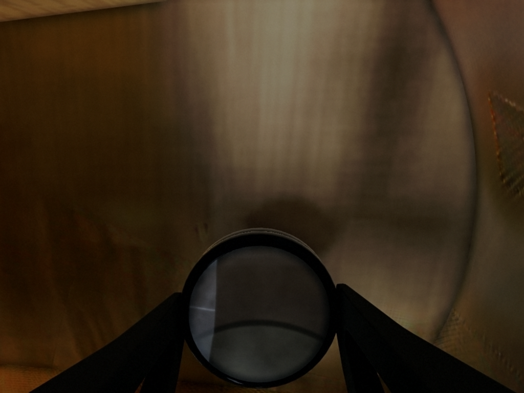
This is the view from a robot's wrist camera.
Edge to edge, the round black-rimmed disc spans 5.2 cm.
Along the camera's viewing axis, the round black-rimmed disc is 10.0 cm out.
